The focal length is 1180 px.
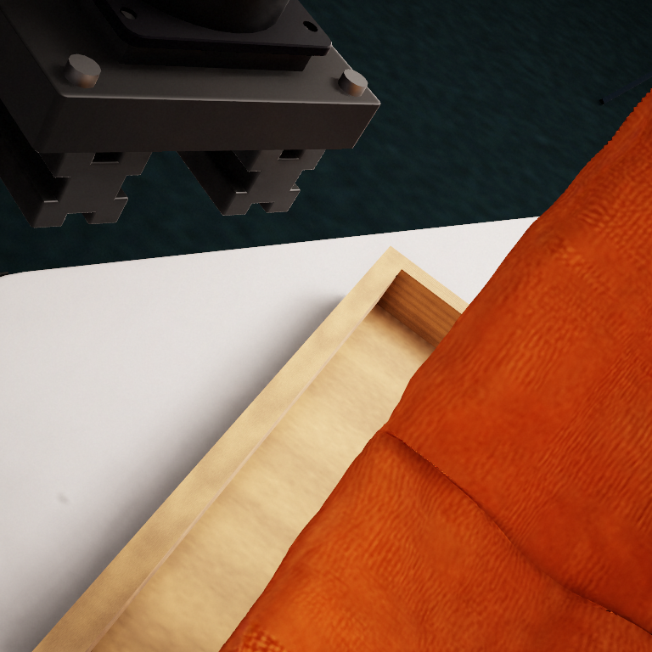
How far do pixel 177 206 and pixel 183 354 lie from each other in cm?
138.6

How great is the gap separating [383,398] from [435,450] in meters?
0.117

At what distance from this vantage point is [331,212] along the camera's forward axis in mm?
1908

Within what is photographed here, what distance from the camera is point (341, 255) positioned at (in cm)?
42.9

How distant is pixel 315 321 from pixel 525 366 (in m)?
0.151

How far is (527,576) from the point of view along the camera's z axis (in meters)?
0.261

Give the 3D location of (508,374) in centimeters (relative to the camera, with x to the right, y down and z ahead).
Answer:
(3.9, 1.0, 25.0)

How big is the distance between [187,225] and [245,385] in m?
1.360

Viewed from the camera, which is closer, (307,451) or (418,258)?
(307,451)

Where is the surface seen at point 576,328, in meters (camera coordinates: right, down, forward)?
(0.053, 0.000, 0.251)

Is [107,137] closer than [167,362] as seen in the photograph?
Yes

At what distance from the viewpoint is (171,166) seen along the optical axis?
1777mm

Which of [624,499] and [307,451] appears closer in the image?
[624,499]

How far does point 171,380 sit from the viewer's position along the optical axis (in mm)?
340

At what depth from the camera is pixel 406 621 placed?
23.7 centimetres

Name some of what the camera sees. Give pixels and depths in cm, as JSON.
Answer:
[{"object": "wooden tray wall", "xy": [115, 599], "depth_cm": 24.8}]

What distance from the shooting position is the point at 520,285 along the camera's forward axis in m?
0.251

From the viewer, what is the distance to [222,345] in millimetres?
362
